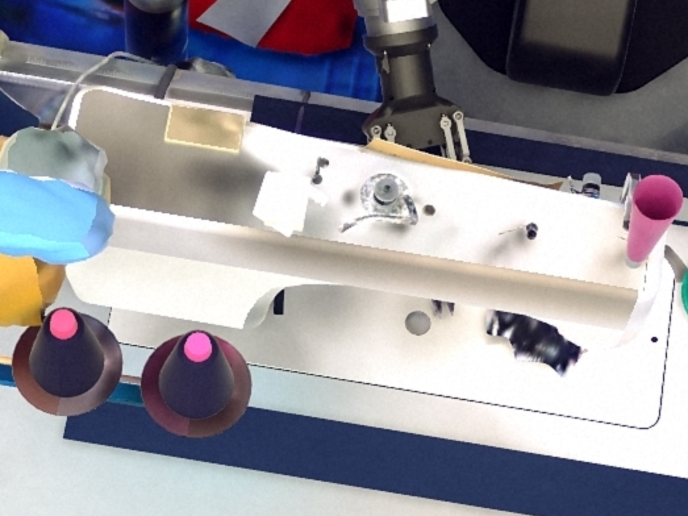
the navy strap near x=284, y=441 to the point at x=362, y=53 straight line: 0.6m.
the pink cone near x=646, y=207 depth from viewpoint: 2.1m.
sensor-to-navy strap near x=284, y=441 distance: 2.3m.
